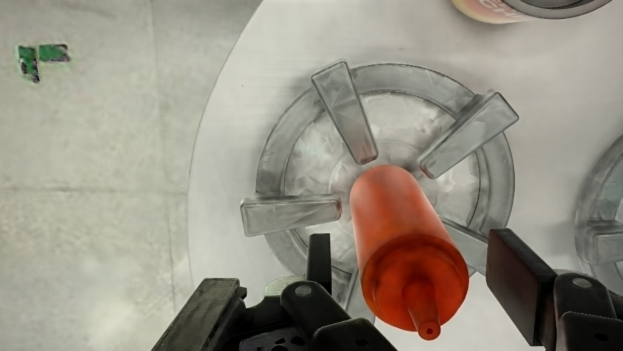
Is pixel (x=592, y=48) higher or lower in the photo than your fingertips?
Higher.

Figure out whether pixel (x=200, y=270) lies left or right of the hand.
Left.

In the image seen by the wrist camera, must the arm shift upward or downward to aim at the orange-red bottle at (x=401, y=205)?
Up.

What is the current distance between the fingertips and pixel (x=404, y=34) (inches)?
4.4 inches.

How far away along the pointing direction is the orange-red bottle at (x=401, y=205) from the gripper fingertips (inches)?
0.3 inches.

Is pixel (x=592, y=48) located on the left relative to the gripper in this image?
No.

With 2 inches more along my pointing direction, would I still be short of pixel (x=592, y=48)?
Yes.

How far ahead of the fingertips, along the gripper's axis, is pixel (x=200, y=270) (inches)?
3.1 inches.

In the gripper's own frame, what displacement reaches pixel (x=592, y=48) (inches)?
4.0 inches right; 2.7 inches up; 3.2 inches forward.

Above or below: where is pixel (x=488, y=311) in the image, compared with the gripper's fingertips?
Below.

